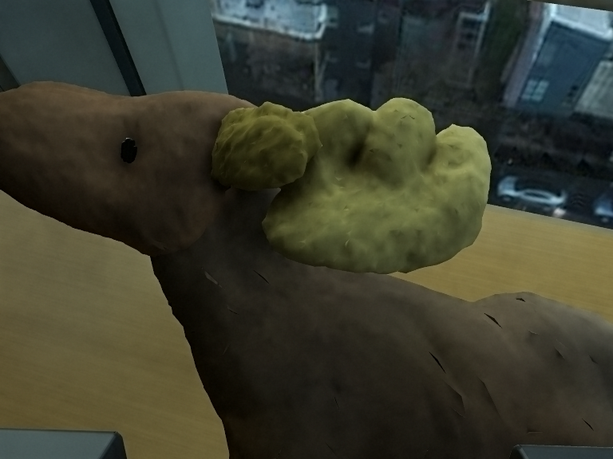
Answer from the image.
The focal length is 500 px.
**How far off is pixel (251, 179) from whoever took this picture?
[A] 0.110 m [B] 0.191 m**
[A] 0.110 m

**How far off is pixel (112, 68) from whoever took this picture?
[A] 0.718 m [B] 1.166 m**
[A] 0.718 m

**How far off is pixel (429, 281) from whoever took this picture?
[A] 0.409 m [B] 4.101 m [C] 0.882 m [D] 1.902 m**
[A] 0.409 m

**How far off is pixel (429, 398) from whoever took this picture?
[A] 0.066 m [B] 0.112 m [C] 0.189 m**
[B] 0.112 m

**How far off is pixel (418, 205) from whoever took this picture?
[A] 0.062 m [B] 0.106 m**
[B] 0.106 m

**How far off is pixel (490, 341) from whoever took this picture?
[A] 0.120 m [B] 0.057 m**
[A] 0.120 m

**In three-dimensional space, how far apart are pixel (429, 281) and pixel (112, 68)?
[A] 0.829 m [B] 0.560 m**
[B] 0.560 m

**Tell me the distance between the camera and pixel (484, 451).
[A] 0.224 m [B] 0.111 m**
[B] 0.111 m

